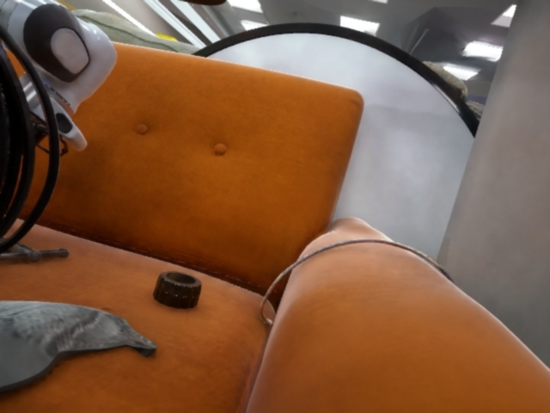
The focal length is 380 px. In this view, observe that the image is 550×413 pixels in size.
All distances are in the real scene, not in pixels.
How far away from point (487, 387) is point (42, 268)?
53.9cm

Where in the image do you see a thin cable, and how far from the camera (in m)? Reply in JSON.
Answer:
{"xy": [287, 270], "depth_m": 0.526}

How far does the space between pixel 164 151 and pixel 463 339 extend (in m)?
0.639

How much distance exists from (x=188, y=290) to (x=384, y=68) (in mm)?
735

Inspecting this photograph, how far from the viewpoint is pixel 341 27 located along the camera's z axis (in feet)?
3.119

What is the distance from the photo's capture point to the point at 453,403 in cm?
16.8

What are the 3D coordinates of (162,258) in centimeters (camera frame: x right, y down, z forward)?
(-21.5, 9.9, 72.6)

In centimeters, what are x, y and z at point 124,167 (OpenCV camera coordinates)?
(-29.1, -7.5, 73.2)

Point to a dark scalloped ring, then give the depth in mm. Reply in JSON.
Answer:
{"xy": [174, 285], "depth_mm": 492}

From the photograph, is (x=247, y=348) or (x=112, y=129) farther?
(x=112, y=129)

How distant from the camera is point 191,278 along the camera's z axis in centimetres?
53.9

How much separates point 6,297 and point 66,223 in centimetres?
35.0

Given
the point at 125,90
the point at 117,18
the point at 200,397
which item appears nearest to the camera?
the point at 200,397

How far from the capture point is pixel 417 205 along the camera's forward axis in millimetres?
918

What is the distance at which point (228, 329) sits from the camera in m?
0.483

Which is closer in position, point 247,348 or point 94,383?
point 94,383

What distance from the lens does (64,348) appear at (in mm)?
329

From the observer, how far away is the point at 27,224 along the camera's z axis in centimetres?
23.1

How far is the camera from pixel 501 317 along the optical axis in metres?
0.423

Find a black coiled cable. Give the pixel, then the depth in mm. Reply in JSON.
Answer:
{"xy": [6, 196], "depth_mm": 208}
